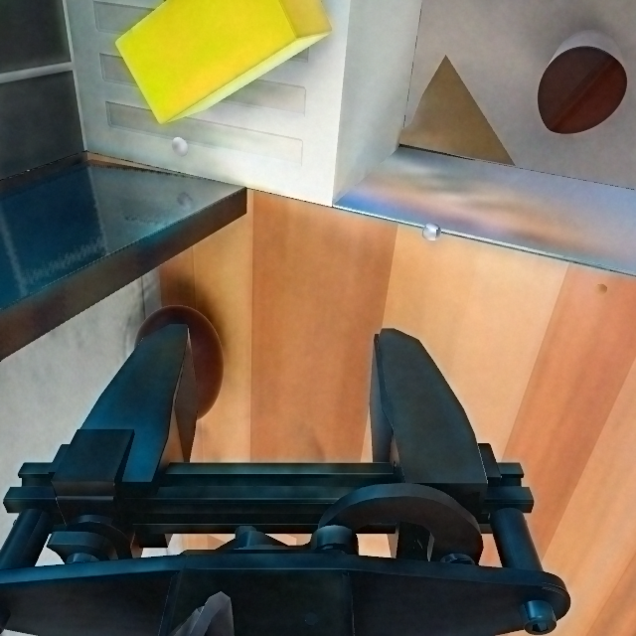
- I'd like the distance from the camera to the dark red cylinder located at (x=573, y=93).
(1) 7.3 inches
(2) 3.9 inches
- (1) 7.3 inches
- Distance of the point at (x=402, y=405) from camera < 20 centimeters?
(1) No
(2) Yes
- (2) Yes
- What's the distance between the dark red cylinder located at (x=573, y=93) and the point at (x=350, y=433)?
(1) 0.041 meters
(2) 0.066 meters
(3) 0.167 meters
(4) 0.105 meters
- (3) 0.167 meters
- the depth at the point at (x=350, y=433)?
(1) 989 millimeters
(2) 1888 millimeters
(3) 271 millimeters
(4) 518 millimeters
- (3) 271 millimeters
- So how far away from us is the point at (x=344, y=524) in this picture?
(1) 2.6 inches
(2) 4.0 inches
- (2) 4.0 inches
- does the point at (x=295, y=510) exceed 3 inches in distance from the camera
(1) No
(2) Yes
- (2) Yes
